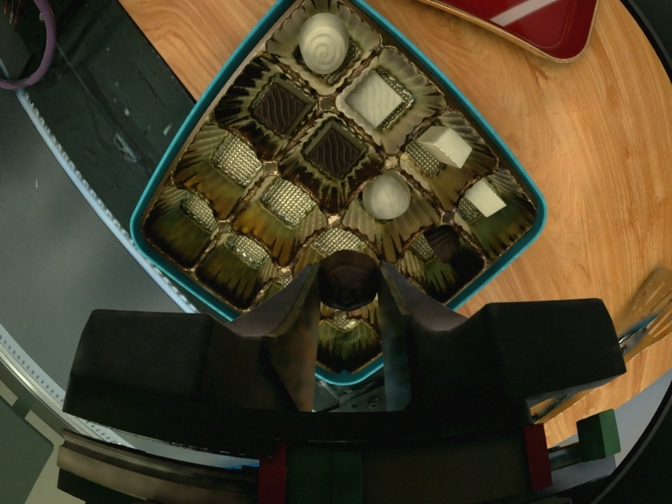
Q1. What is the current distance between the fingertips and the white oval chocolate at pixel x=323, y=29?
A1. 11.5 centimetres

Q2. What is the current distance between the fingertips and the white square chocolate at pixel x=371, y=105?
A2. 9.2 centimetres

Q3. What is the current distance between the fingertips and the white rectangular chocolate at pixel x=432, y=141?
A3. 8.2 centimetres

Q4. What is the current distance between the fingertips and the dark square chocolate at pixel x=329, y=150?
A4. 7.6 centimetres

